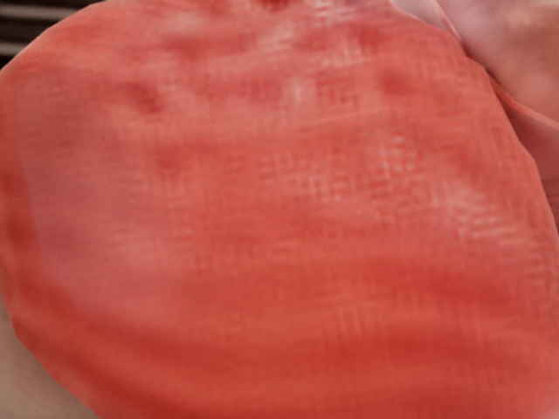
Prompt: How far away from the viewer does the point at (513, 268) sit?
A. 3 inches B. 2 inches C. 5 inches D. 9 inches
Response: A. 3 inches

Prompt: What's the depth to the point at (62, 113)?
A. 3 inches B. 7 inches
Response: A. 3 inches

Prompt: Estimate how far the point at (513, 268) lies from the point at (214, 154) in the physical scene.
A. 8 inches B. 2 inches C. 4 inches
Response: B. 2 inches

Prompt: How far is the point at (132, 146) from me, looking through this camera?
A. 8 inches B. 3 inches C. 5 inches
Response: B. 3 inches

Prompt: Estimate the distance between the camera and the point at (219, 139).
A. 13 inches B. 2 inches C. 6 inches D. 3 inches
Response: D. 3 inches

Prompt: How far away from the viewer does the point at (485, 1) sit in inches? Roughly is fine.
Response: 3 inches

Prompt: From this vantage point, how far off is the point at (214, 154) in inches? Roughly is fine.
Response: 3 inches

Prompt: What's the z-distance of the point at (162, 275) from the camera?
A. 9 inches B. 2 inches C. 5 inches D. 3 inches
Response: D. 3 inches

